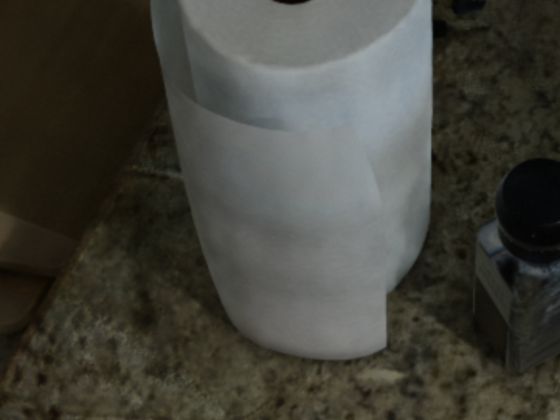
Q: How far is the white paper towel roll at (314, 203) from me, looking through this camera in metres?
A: 0.97
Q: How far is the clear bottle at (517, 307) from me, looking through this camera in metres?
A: 1.06
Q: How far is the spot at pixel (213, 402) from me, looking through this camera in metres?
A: 1.15
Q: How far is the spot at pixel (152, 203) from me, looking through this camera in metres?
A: 1.22
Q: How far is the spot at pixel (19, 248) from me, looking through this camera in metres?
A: 1.31
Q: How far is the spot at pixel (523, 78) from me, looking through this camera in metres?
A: 1.25
